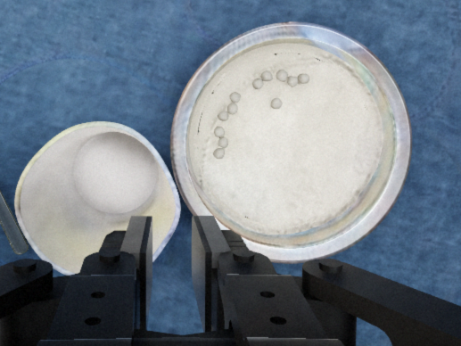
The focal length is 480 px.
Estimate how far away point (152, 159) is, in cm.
30.6
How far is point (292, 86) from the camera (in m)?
0.285
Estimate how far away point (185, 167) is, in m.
0.273
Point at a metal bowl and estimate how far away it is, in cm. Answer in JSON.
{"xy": [389, 114], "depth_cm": 27.4}
